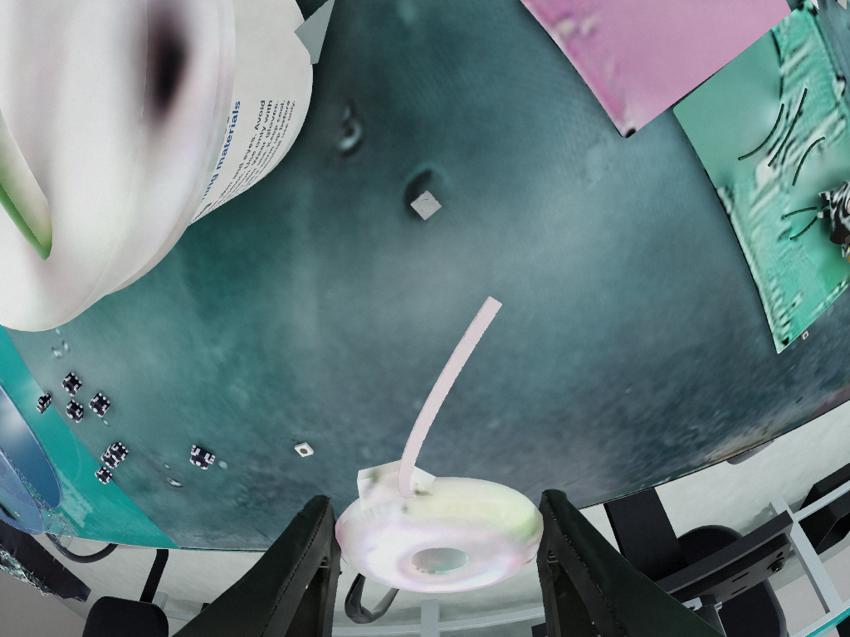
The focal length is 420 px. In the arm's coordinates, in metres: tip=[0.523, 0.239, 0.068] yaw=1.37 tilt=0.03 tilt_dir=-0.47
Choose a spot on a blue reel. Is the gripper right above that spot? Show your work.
Blue reel: at (34, 474)
Spot straight below the gripper: (434, 393)
Offset right in the picture ~ -0.263 m
Offset up in the picture ~ -0.084 m
Picture right, in the arm's axes = (cos(yaw), sin(yaw)) = (cos(1.37), sin(1.37)) = (0.199, 0.980)
Picture up, in the arm's axes = (-sin(yaw), cos(yaw)) = (-0.980, 0.199)
Move = offset right * picture right + offset up * picture up = -0.263 * (0.199, 0.980) + (-0.084) * (-0.980, 0.199) = (0.030, -0.274) m
New position = tip + move = (0.523, 0.239) + (0.030, -0.274) = (0.553, -0.035) m
Distance to move = sqrt(0.030**2 + (-0.274)**2) = 0.276 m
Lined up (within 0.02 m)? 0.276 >= 0.02, so no
